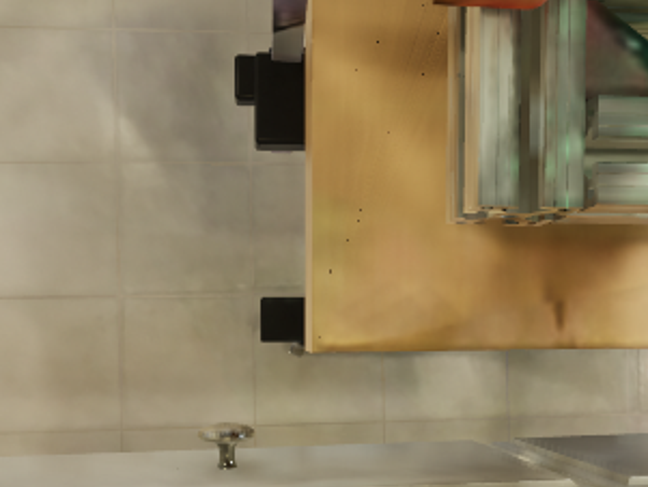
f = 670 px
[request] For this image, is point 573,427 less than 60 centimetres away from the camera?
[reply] No.
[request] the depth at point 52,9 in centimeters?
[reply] 116.2 centimetres.
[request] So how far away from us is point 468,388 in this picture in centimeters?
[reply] 115.3 centimetres.
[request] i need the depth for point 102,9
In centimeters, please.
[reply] 117.2 centimetres.
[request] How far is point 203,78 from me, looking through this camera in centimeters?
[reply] 117.6 centimetres.
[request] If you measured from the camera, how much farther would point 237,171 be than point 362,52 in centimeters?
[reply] 88.4 centimetres.
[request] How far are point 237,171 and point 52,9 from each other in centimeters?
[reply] 40.1 centimetres.
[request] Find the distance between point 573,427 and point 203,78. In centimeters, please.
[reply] 88.4 centimetres.
